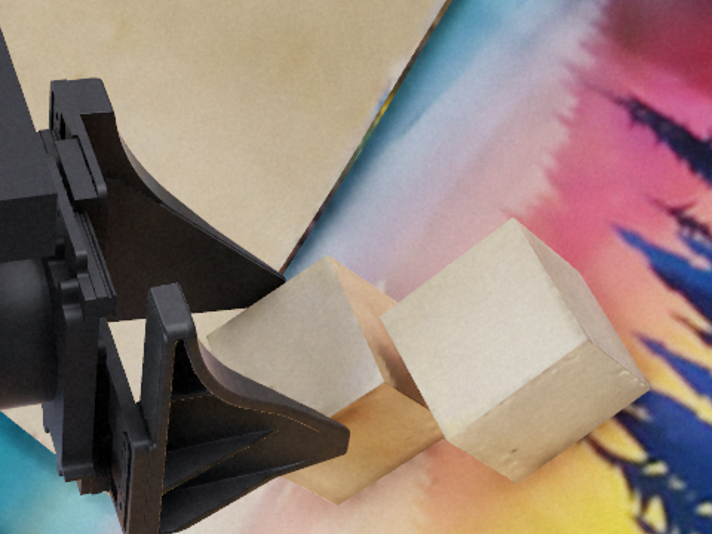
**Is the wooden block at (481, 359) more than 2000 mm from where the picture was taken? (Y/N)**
N

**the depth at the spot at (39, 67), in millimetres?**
approximately 992 mm

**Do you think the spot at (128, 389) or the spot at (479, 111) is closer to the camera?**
the spot at (128, 389)

